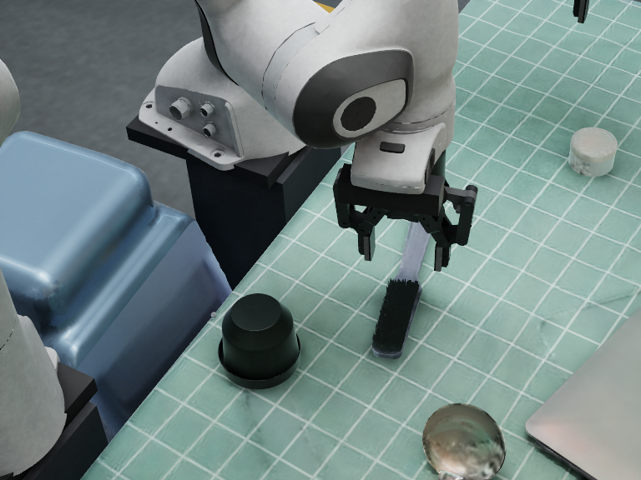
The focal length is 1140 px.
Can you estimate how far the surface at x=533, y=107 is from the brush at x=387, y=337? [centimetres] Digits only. 42.9
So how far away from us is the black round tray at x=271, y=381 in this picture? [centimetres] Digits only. 111.6
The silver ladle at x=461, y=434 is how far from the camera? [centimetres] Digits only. 105.1
